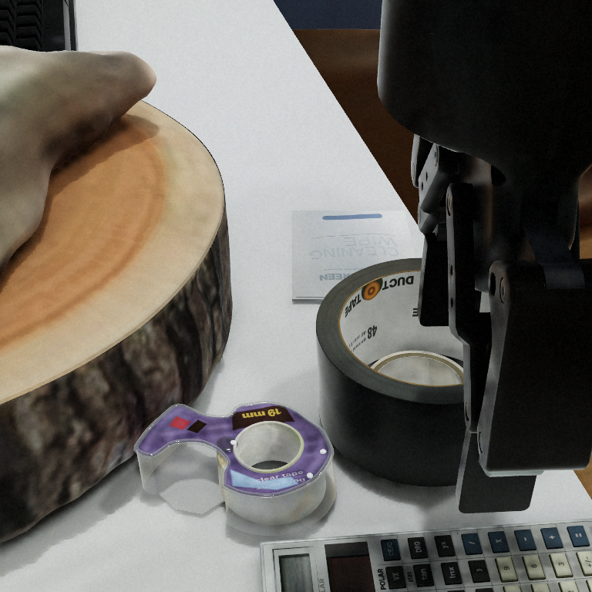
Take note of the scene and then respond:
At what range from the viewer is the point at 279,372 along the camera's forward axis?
510 mm

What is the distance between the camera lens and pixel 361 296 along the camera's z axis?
0.48 meters

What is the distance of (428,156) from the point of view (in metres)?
0.33

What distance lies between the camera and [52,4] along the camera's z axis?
790 mm

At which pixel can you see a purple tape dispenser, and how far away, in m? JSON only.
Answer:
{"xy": [267, 500], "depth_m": 0.419}

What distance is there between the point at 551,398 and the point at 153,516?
0.745ft

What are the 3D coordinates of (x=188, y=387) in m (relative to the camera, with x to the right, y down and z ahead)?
(-0.047, 0.040, 0.469)

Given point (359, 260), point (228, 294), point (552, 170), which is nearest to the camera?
point (552, 170)

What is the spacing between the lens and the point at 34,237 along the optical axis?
47.8cm

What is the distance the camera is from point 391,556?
40.7 cm

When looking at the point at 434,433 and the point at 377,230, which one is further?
the point at 377,230

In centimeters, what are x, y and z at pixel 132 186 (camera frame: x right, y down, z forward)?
(-7.8, -5.3, 51.4)

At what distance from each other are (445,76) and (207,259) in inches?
9.52

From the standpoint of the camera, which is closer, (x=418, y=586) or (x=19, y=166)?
(x=418, y=586)

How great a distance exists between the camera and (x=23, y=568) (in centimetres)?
42.0

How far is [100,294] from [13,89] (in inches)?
4.15

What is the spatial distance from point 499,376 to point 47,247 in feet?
0.88

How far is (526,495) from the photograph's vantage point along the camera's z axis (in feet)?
1.05
